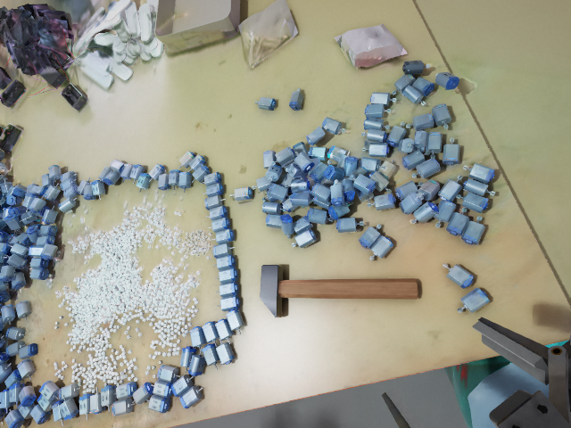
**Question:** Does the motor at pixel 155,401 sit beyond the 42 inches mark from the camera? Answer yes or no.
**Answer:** no

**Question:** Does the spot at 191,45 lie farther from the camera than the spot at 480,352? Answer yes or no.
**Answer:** yes

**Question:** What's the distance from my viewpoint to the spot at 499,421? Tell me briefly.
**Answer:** Looks like 6.9 inches.

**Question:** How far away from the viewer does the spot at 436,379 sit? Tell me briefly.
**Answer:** I'd say 40.8 inches.

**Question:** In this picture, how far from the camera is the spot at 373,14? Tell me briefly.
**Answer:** 22.6 inches.

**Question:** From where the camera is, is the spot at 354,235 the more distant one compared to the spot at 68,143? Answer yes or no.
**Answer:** no

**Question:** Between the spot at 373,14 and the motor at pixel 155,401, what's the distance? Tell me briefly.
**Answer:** 26.7 inches or so.

